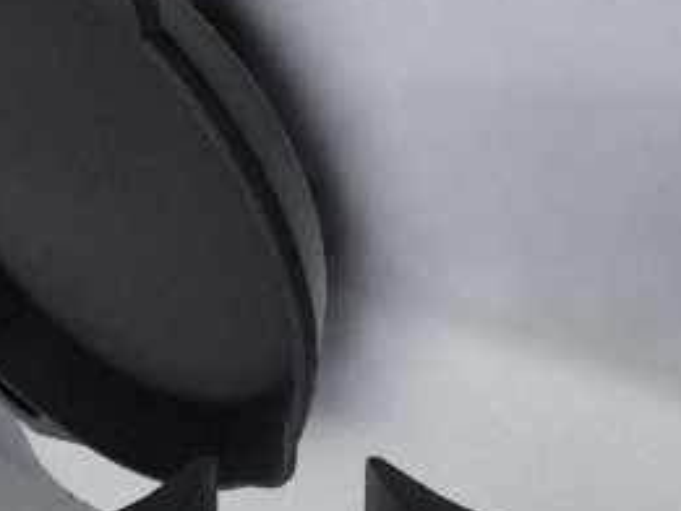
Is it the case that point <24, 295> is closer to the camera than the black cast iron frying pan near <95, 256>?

No.

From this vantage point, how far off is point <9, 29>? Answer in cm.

~20.7 cm.

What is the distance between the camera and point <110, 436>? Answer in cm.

~28.2 cm.

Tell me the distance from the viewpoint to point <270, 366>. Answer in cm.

~24.0 cm.

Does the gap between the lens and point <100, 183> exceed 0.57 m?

No.

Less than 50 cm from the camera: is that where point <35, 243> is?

Yes.

